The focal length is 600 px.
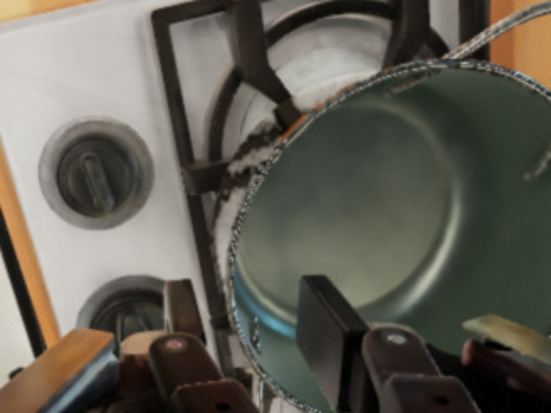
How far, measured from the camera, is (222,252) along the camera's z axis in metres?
0.22

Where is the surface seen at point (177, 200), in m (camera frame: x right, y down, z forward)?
(-0.045, -0.002, 0.274)

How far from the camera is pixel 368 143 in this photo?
0.884 feet

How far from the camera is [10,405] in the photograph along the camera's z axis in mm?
87

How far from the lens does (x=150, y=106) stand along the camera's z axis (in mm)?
261

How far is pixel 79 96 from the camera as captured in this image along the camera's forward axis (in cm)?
25.0

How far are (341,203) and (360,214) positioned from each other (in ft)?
0.03

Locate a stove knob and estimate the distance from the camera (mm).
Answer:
[88, 183], 245 mm

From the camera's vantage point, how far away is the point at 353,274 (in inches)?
11.17

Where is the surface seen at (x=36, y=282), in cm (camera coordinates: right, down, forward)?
(-11.8, 3.7, 27.9)

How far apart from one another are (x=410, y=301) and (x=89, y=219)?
0.15 metres

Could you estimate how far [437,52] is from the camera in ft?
0.91

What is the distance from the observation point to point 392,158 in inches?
10.81

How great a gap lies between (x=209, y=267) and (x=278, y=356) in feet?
0.18
